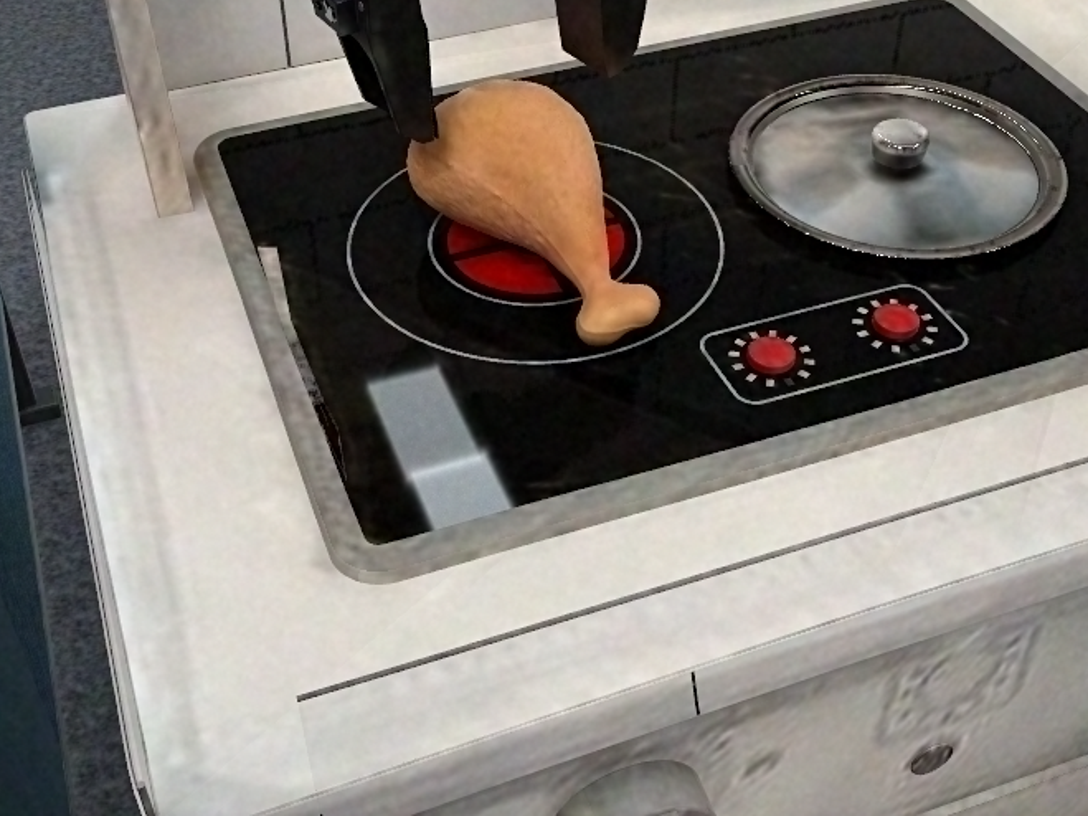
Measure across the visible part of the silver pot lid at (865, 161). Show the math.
Physical size ~ 9.9 cm
Edges: (730, 142), (1066, 190)
Apparent size = sqrt((1066 - 730)**2 + (190 - 142)**2) = 339 px
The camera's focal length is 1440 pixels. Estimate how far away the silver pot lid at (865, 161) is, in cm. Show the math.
Depth = focal length * physical size / apparent size = 1440 * 9.9 / 339 = 42.1 cm
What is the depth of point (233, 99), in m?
0.48
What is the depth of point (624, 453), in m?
0.35
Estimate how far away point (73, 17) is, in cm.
187.6
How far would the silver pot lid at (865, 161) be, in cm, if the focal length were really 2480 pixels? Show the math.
Depth = focal length * physical size / apparent size = 2480 * 9.9 / 339 = 72.4 cm
